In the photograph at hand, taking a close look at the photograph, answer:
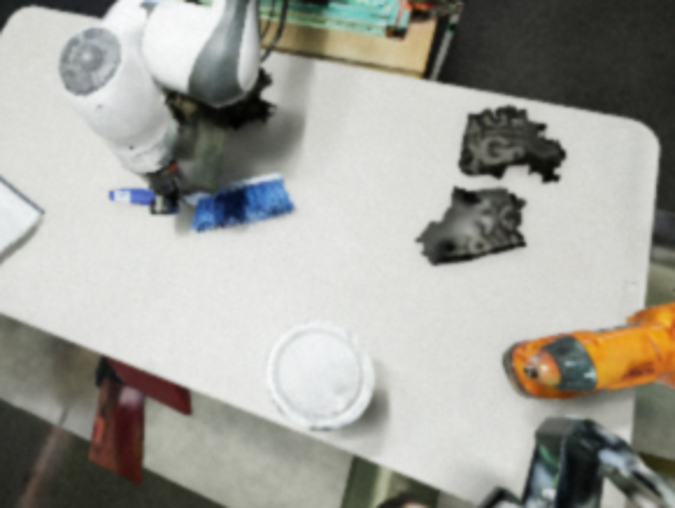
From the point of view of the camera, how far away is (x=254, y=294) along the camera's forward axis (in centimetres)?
74.0

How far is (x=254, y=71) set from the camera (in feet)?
1.67

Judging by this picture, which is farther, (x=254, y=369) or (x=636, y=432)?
(x=636, y=432)

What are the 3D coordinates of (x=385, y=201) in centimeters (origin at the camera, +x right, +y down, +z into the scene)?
(6.7, -8.5, 79.5)

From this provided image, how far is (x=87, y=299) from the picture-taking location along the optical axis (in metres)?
0.72

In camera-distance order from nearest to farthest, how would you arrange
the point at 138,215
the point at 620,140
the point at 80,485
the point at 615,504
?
1. the point at 615,504
2. the point at 138,215
3. the point at 620,140
4. the point at 80,485

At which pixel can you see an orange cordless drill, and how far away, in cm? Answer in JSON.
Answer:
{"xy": [543, 369], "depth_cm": 49.4}

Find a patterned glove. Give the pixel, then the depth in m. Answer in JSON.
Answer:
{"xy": [482, 157], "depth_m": 0.811}

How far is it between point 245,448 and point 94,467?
471 mm

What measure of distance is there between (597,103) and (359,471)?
1.44 m

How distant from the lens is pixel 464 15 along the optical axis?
196.0 cm

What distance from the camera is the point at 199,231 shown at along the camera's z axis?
757 mm

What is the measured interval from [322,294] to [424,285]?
0.15m

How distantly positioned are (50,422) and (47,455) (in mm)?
94

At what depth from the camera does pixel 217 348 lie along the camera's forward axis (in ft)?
2.34

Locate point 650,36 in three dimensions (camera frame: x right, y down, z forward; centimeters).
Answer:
(107.3, -78.4, 194.4)

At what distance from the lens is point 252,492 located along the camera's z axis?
145.0 centimetres

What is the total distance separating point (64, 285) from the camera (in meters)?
0.73

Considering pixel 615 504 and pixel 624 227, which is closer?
pixel 615 504
